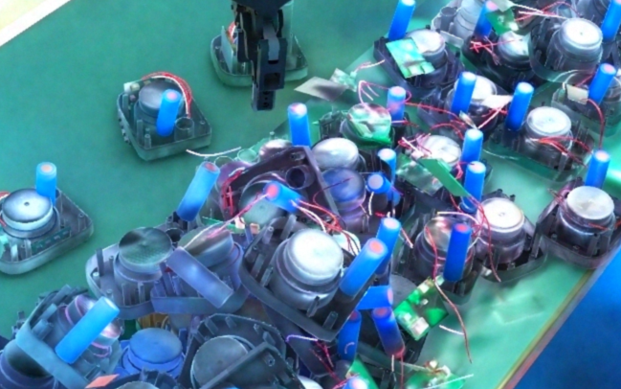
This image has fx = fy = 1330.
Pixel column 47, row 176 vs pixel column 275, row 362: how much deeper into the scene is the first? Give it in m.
0.26 m.
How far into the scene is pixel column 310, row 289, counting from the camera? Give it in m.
1.19 m.
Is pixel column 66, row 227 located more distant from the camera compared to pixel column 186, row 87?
No.
